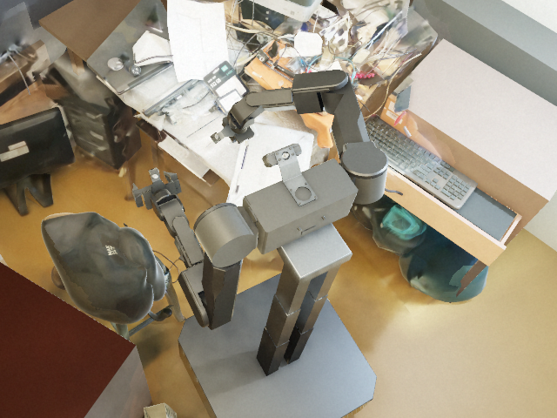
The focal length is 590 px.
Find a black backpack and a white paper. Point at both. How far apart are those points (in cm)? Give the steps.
Black backpack: pixel (89, 248), depth ≈ 183.1 cm
White paper: pixel (199, 31), depth ≈ 219.4 cm
Gap across the image ≈ 82.8 cm
Depth gap = 219.4 - 183.1 = 36.3 cm
Straight-line distance = sqrt(gap across the image^2 + depth gap^2) = sqrt(82.8^2 + 36.3^2) = 90.4 cm
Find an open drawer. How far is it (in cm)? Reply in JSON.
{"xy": [491, 225], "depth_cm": 203.0}
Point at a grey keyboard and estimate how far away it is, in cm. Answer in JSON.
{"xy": [399, 152], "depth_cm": 212.5}
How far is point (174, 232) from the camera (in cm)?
172.5
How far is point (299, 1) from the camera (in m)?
2.047
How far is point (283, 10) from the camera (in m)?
2.104
